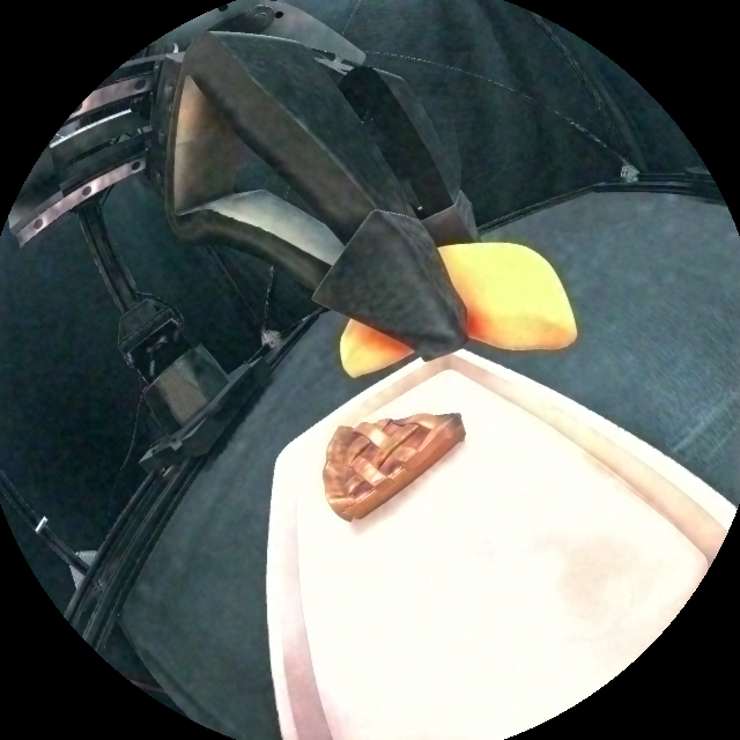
Between the spot at (334, 582) and the spot at (337, 417), the one closer to the camera is the spot at (334, 582).
The z-distance from the camera to the spot at (303, 513) is 13.1 centimeters.
Along the depth axis, the spot at (283, 387) lies beyond the brown triangular wedge at (380, 467) by 23.7 centimeters.
Looking through the camera, the spot at (460, 266) is about 5.9 centimeters away.
